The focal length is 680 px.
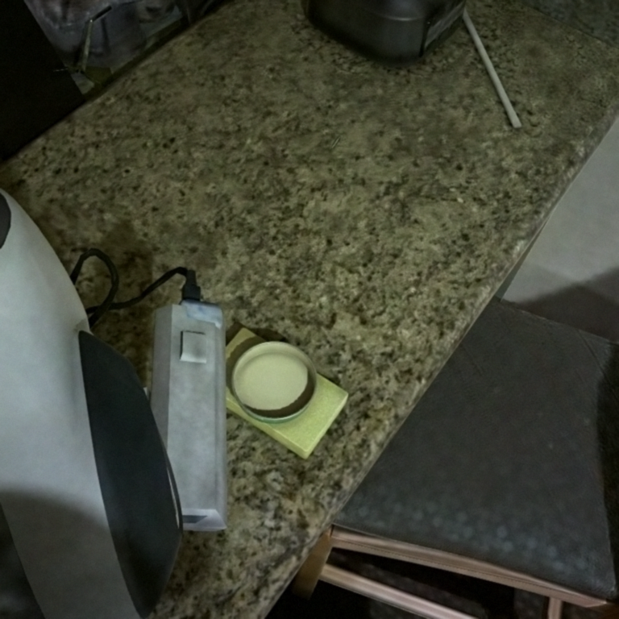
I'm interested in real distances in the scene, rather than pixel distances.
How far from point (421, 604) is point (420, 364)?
747 millimetres

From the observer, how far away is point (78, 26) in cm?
89.8

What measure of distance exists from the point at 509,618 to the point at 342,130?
1141mm

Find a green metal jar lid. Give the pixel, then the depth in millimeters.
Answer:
(270, 368), 605 millimeters

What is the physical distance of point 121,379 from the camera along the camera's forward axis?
10.23 inches

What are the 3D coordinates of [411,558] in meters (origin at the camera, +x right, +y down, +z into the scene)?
(0.139, 0.340, 0.937)

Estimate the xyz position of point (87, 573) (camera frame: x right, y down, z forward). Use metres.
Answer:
(-0.071, 0.084, 0.218)

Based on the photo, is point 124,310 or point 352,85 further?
point 352,85

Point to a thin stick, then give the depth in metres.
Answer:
(490, 67), 0.858 metres

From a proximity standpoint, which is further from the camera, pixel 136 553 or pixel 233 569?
pixel 233 569

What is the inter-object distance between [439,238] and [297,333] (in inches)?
7.48

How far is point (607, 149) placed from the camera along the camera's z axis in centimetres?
103.9

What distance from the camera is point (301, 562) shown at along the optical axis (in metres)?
0.556

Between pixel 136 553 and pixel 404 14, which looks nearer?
pixel 136 553

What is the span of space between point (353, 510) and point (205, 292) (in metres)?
0.407

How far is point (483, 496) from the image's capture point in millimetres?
919

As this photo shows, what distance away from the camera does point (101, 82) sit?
0.907m

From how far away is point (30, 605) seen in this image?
0.213 m

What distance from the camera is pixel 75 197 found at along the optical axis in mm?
717
